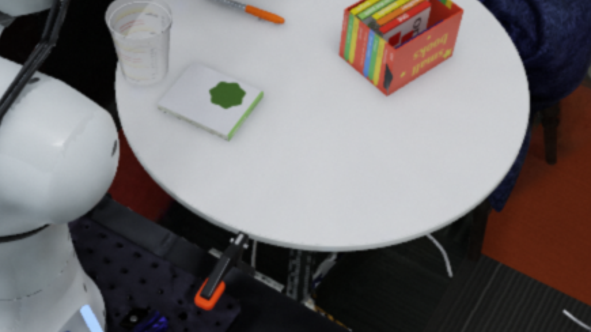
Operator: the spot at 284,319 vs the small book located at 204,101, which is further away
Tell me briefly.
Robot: The small book located at 204,101 is deeper.
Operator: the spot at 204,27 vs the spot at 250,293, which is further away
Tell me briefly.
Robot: The spot at 204,27 is deeper.
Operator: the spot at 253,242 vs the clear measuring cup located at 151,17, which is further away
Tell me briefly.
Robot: The spot at 253,242 is deeper.
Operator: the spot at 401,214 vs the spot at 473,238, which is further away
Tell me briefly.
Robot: The spot at 473,238 is deeper.
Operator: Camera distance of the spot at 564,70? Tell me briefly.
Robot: The spot at 564,70 sits about 1.69 metres away.
